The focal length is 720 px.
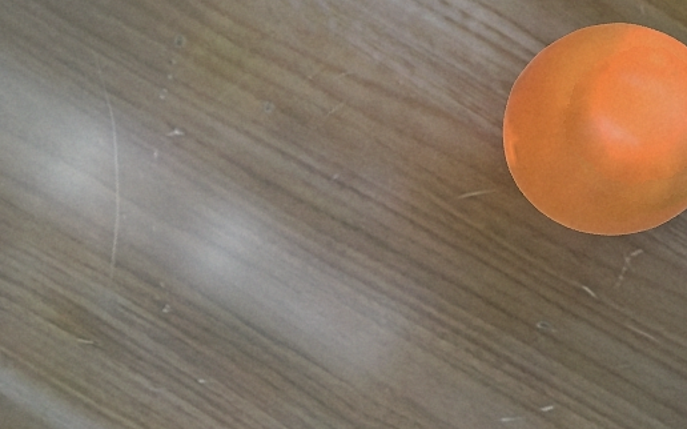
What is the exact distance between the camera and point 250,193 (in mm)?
302

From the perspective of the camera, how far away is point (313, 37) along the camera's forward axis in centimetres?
29.9

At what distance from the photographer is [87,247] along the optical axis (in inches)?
11.93

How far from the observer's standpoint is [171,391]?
30.7 centimetres

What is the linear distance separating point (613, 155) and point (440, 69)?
3.74 inches

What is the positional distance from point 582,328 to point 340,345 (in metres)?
0.104

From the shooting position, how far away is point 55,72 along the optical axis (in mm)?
299

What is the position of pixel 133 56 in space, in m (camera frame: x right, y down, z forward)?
(-0.087, -0.065, 0.299)

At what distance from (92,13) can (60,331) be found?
0.132m

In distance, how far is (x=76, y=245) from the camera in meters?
0.303

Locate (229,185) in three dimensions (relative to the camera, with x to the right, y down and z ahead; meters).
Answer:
(-0.048, -0.012, 0.302)

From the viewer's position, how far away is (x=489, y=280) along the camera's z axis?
305 millimetres

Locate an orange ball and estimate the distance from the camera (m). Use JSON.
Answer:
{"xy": [594, 97], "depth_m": 0.229}

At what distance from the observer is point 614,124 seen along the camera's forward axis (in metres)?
0.227
